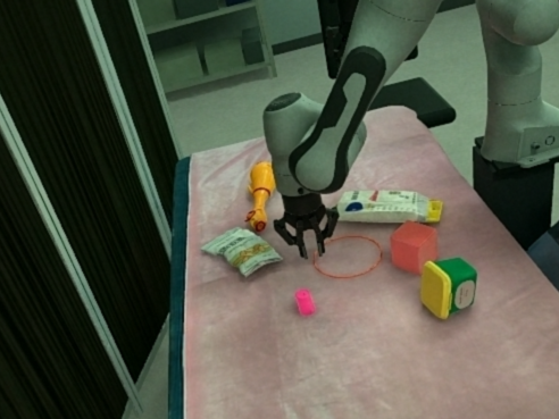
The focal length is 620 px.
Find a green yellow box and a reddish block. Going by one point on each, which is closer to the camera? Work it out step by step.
Green yellow box: at (449, 283), depth ≈ 103.7 cm
Reddish block: at (419, 241), depth ≈ 116.8 cm
Depths: 103.7 < 116.8
Closer: green yellow box
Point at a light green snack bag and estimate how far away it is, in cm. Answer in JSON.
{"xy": [249, 246], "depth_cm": 136.5}
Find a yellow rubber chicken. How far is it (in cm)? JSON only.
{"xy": [263, 192], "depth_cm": 154.2}
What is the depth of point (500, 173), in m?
1.415
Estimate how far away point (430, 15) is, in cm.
86.8
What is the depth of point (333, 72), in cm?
256.7
